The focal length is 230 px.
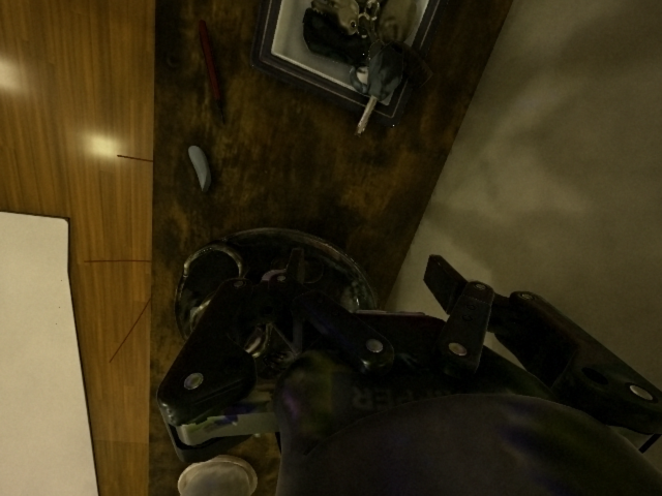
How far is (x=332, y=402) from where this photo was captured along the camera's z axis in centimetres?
6.1

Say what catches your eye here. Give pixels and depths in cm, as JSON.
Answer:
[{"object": "oblong remote fob", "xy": [327, 39], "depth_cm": 23.0}]

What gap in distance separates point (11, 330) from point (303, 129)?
1.867 m

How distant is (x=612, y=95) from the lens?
0.146 metres

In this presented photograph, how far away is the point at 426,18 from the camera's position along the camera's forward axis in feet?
0.745

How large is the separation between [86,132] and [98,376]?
1.300 meters

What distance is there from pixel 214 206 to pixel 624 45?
37.5cm

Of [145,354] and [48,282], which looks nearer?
[48,282]

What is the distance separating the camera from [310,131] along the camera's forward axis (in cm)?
27.7

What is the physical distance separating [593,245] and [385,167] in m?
0.209

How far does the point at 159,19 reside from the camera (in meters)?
0.230

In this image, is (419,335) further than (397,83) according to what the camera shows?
No

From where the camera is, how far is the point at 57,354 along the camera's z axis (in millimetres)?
1231

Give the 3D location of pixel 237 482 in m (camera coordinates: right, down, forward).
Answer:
(-0.185, 0.462, 0.459)

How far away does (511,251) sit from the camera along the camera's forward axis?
0.189 metres

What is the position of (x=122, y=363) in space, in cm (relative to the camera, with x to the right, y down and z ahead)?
(-116.0, 64.2, 129.7)

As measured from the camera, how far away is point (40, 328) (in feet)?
3.826

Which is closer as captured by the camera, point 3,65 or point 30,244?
point 3,65
